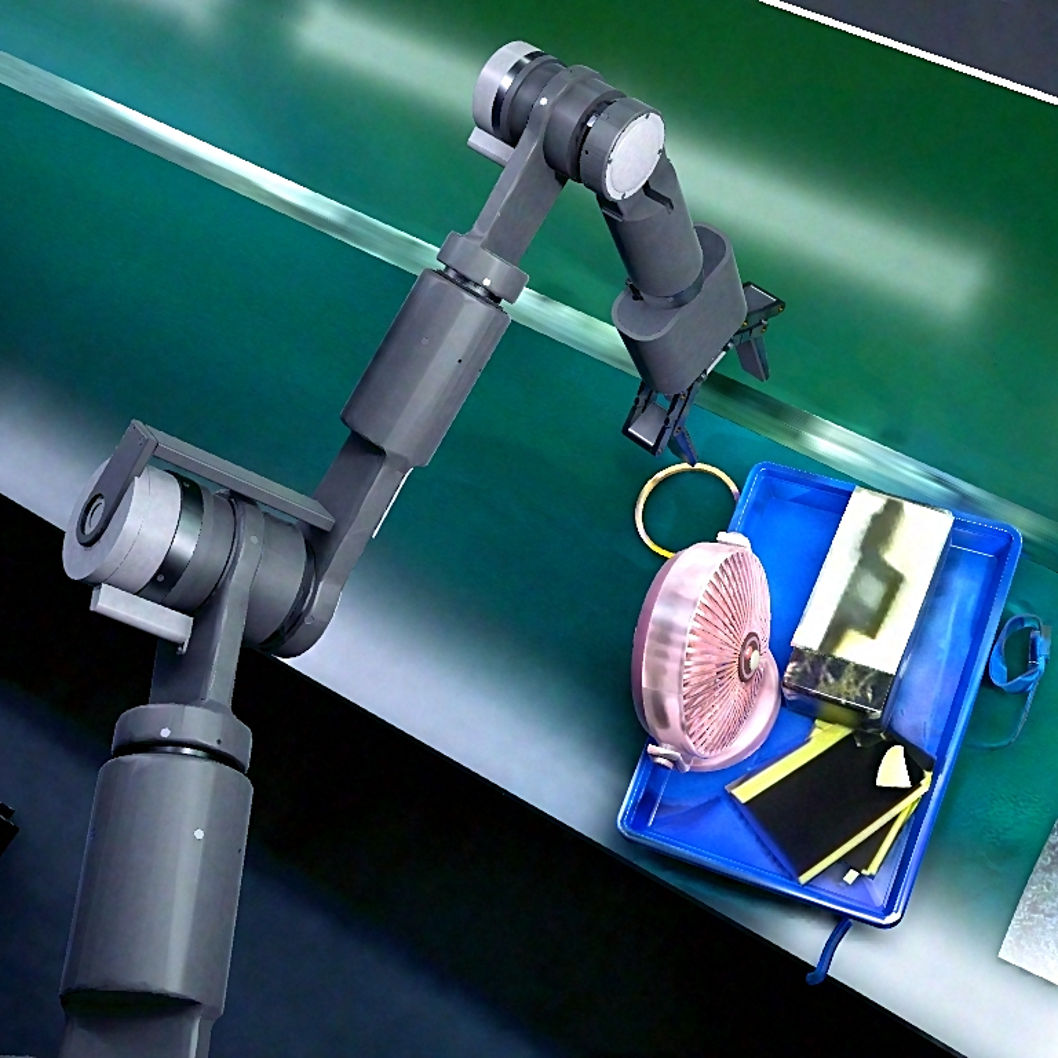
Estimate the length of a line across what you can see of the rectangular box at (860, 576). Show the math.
Actual size ≈ 7.5 cm
Opposite edges: (824, 562), (922, 600)
Apparent size = √((922 - 824)² + (600 - 562)²) = 105 px
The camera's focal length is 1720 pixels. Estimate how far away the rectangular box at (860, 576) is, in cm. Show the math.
Depth = focal length · actual size / apparent size = 1720 · 7.5 / 105 = 122.9 cm
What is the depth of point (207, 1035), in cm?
86.3
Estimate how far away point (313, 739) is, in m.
2.188
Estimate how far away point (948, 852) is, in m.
1.223
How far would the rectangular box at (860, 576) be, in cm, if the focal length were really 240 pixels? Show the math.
Depth = focal length · actual size / apparent size = 240 · 7.5 / 105 = 17.1 cm
